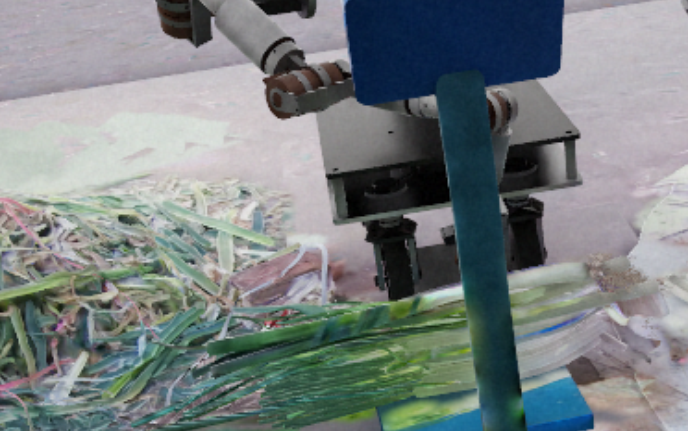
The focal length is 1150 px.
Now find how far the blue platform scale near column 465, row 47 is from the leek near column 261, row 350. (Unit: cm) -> Looks like 70 centimeters.
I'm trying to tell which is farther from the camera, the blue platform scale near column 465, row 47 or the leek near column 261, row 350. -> The leek is more distant.
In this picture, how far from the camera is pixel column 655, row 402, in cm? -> Depth: 192 centimeters.
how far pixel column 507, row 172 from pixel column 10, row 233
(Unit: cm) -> It comes to 103 centimeters.
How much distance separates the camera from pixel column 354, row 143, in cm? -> Depth: 219 centimeters.
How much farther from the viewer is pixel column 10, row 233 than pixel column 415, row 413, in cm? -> By about 59 centimeters.
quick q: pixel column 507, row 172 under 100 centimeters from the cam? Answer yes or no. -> No.
